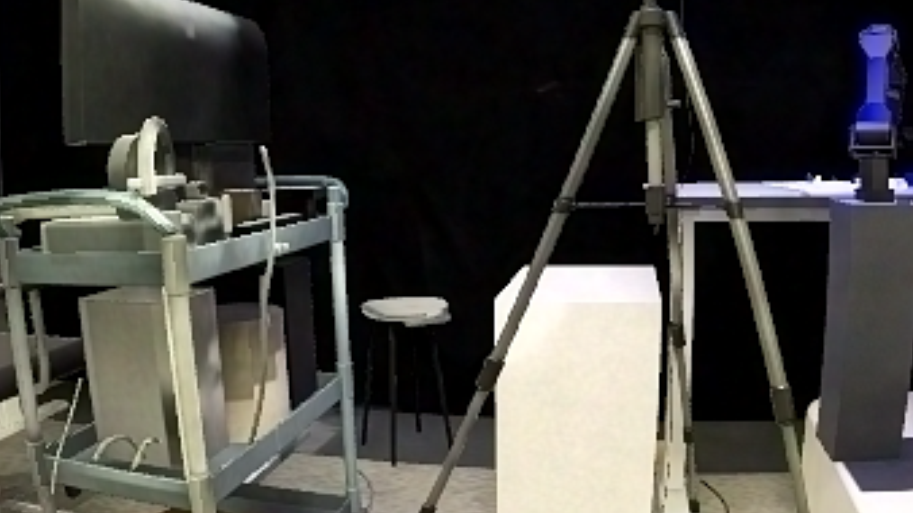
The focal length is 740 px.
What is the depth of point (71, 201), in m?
0.922
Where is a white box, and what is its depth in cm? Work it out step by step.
Location: (590, 452)
Edges: (497, 396), (658, 403)
Apparent size = √((658 − 497)² + (403 − 396)²) = 161 px
Physical size ≈ 35.7 cm
Distance = focal length × physical size / apparent size = 740 × 35.7 / 161 = 164.1 cm
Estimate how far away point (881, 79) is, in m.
1.198
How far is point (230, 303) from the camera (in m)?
1.446
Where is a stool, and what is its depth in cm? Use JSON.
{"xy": [430, 311], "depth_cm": 203.9}
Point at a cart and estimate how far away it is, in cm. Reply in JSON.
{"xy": [122, 260], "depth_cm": 99.4}
